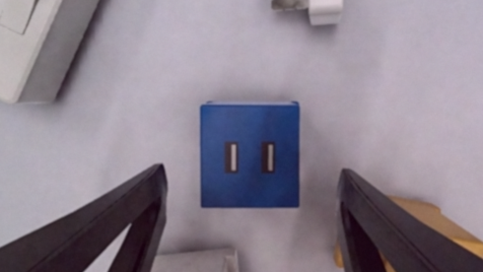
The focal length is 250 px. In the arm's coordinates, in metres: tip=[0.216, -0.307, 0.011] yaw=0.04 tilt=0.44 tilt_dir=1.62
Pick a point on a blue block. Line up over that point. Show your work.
Blue block: pixel (254, 149)
Spot straight below the gripper: (251, 171)
Gap right in the image ≈ 0.001 m
Gap up in the image ≈ 0.010 m
Image right, in the arm's axes = (cos(yaw), sin(yaw)) = (cos(0.04), sin(0.04)) = (0.999, 0.040)
Image up, in the arm's axes = (-sin(yaw), cos(yaw)) = (-0.040, 0.999)
Move = gap right · image right + gap up · image up = 0.001 · (0.999, 0.040) + 0.010 · (-0.040, 0.999) = (0.001, 0.010) m
New position = tip + move = (0.216, -0.307) + (0.001, 0.010) = (0.217, -0.297) m
Distance to move = √(0.001² + 0.010²) = 0.010 m
Lined up to begin with (within 0.02 m)? 0.010 < 0.02, so yes
